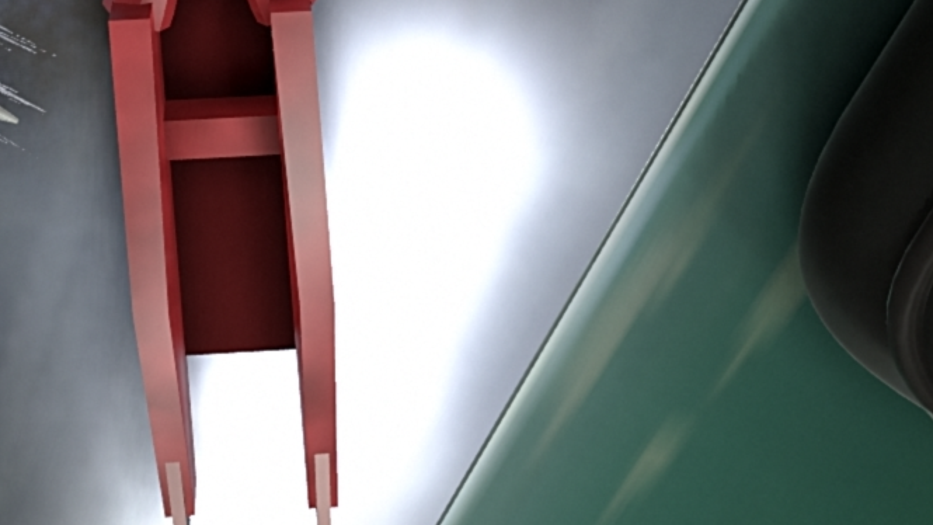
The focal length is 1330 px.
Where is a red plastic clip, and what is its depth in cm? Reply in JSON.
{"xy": [254, 83], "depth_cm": 13.1}
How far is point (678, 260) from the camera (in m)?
0.178
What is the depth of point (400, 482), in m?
0.166
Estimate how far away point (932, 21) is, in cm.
13.9
